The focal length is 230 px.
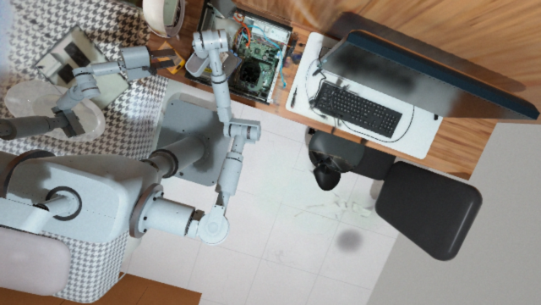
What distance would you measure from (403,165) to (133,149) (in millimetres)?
1714

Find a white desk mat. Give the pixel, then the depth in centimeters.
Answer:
(421, 135), 126.7 centimeters

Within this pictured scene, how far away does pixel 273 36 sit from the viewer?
1.075m

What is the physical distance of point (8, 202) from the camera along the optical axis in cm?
43.5

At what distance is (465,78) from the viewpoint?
2.527ft

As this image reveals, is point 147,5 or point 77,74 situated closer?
point 77,74

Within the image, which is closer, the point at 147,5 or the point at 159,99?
the point at 147,5

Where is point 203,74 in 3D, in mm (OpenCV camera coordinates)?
(-315, -367, 1089)

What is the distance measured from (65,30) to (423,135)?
200.2cm

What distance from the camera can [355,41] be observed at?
0.734 meters

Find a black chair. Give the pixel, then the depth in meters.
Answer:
(438,216), 1.191 meters

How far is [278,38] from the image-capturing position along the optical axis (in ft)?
3.533

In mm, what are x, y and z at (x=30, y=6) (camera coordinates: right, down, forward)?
(-1247, -756, 1204)

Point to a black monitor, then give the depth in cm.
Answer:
(374, 62), 82.2 cm

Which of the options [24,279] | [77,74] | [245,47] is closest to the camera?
[77,74]

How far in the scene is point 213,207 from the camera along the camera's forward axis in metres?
0.671

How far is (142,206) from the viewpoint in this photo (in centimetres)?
63.9

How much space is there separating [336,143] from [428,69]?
85.6 cm

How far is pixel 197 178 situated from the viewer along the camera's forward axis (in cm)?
175.4

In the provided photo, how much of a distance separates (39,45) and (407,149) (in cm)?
207.1

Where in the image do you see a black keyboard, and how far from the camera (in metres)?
(374, 119), 1.231 metres
